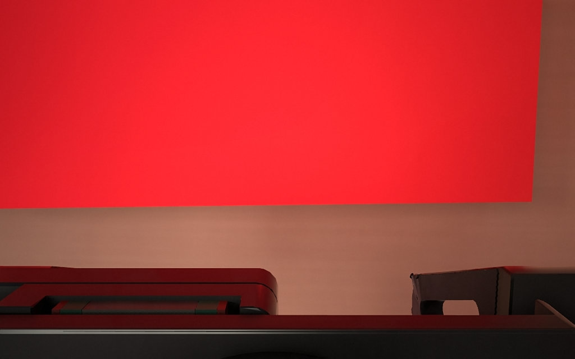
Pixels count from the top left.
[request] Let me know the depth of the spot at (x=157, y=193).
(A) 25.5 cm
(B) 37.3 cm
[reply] A
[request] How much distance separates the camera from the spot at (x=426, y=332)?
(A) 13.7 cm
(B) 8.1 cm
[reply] B
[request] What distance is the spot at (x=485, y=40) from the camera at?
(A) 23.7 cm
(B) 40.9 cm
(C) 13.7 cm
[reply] A
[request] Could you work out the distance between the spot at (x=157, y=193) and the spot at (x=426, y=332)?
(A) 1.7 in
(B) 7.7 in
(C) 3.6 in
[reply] B
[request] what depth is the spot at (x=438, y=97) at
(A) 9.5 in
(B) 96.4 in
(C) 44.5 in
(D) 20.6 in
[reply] A
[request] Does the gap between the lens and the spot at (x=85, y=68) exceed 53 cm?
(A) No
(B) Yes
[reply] A
